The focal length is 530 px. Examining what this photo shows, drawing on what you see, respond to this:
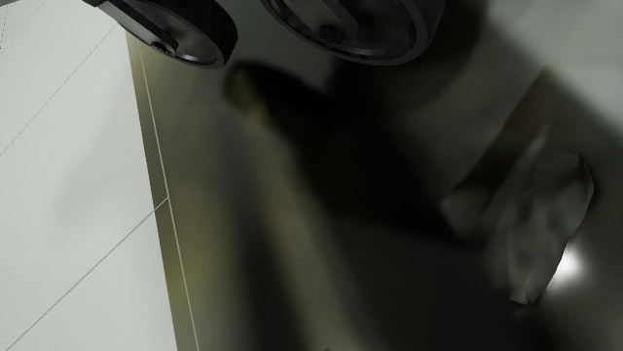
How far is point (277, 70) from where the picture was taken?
70.2 cm

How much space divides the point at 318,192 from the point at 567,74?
0.850ft

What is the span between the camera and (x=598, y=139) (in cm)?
40.0

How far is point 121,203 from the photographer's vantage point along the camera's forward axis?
815 mm

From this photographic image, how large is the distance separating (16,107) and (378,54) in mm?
1179

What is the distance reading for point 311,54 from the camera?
0.670m

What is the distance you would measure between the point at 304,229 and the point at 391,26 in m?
0.220

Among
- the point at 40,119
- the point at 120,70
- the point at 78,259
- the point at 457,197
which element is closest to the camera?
the point at 457,197

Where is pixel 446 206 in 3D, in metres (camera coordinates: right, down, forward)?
(0.117, 0.027, 0.458)

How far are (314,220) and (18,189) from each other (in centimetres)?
83.7

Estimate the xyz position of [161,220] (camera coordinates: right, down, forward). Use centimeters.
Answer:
(-20.7, 6.2, 72.6)

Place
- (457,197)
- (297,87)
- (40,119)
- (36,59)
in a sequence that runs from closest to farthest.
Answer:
1. (457,197)
2. (297,87)
3. (40,119)
4. (36,59)

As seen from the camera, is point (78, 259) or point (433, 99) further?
point (78, 259)

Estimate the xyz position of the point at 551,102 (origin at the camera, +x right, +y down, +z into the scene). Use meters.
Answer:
(0.199, -0.060, 0.437)

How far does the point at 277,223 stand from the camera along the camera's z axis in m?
0.579

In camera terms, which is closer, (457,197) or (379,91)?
(457,197)

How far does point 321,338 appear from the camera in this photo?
48.1cm

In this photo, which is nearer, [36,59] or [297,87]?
[297,87]

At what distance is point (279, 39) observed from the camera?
0.730 meters

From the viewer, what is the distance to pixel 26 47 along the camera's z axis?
155.4cm

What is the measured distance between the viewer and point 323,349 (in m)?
0.475

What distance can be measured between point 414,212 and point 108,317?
1.508ft

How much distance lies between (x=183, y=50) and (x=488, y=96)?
45.5cm
